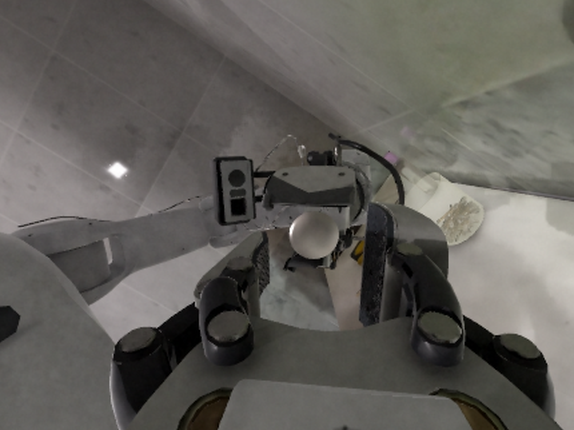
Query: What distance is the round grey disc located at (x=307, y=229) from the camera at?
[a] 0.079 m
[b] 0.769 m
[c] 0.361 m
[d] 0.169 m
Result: [d] 0.169 m
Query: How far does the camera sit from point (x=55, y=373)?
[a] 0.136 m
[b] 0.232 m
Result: [b] 0.232 m
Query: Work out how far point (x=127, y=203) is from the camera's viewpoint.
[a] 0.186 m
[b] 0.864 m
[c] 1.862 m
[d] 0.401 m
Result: [b] 0.864 m
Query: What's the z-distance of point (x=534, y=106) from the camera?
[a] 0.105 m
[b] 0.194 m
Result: [b] 0.194 m
